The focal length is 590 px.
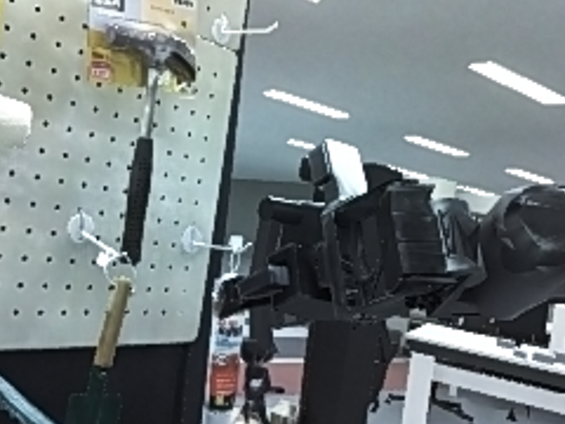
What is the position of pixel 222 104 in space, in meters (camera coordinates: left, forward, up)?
(0.084, 0.800, 0.146)

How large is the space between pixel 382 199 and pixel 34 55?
14.93 inches

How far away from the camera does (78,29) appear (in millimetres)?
621

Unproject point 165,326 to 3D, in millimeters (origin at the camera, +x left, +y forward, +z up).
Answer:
(153, 760, -147)

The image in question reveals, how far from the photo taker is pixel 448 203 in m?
0.496

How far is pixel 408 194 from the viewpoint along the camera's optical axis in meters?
0.499

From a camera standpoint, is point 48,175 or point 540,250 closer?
point 540,250

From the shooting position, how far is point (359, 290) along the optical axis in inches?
21.56

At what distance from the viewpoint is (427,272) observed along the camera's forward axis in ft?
1.536

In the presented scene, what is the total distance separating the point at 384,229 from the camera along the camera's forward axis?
0.505 meters

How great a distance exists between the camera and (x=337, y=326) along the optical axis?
2.200 m

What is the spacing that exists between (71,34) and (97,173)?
157 mm

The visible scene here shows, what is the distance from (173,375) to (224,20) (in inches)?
19.41

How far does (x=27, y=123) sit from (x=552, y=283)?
16.96 inches

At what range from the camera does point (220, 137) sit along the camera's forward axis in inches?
31.58
